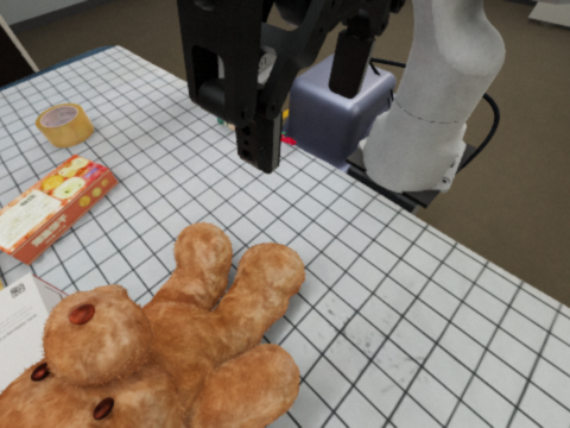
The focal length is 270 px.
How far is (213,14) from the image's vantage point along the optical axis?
7.6 centimetres

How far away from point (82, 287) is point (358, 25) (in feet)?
1.566

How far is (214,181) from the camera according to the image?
1.721ft

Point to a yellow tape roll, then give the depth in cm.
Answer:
[54, 124], 58.4 cm

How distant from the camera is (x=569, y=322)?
0.399 meters

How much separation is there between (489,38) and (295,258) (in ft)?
1.162

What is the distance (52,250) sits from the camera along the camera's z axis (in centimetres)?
42.6

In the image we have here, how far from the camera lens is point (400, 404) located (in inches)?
13.14

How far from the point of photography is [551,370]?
365mm

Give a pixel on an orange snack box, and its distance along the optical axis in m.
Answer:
(45, 218), 0.412 m

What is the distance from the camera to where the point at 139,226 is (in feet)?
1.507

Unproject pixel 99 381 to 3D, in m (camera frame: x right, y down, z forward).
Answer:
(-0.119, 0.106, 0.164)

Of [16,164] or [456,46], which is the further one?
[16,164]

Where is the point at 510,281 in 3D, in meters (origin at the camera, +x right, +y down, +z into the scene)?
(0.324, 0.098, 0.430)

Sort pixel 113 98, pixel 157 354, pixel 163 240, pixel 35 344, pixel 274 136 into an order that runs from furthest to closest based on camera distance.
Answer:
pixel 113 98
pixel 163 240
pixel 35 344
pixel 157 354
pixel 274 136

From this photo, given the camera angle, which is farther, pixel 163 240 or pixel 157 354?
pixel 163 240

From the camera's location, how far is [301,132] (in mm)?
775

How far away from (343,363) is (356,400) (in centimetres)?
4.0

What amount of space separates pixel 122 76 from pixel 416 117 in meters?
0.773

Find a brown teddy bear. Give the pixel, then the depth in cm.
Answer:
[149,367], 19.9 cm
